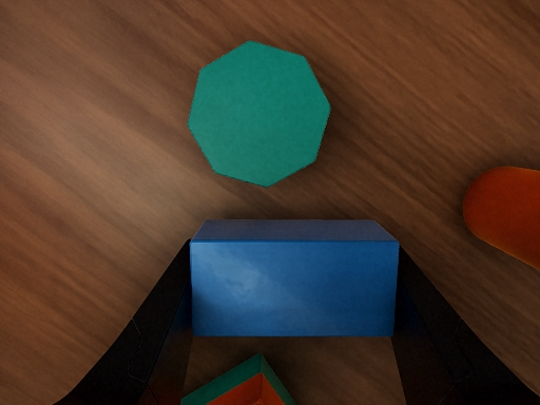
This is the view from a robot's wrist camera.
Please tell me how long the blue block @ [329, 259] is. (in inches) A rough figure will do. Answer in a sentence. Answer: I'd put the blue block @ [329, 259] at 2 inches.
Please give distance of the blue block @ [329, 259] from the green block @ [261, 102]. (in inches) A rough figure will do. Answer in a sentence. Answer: It comes to 2 inches.
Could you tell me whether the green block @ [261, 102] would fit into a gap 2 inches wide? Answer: Yep.
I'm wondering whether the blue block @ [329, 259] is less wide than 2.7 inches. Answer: Yep.
